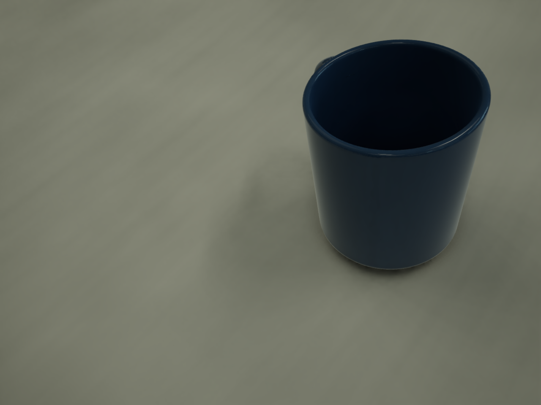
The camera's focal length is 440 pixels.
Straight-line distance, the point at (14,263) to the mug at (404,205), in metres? approx. 0.257 m
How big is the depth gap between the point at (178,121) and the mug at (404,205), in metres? approx. 0.167 m
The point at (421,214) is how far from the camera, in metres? approx. 0.199 m
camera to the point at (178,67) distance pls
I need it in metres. approx. 0.410 m
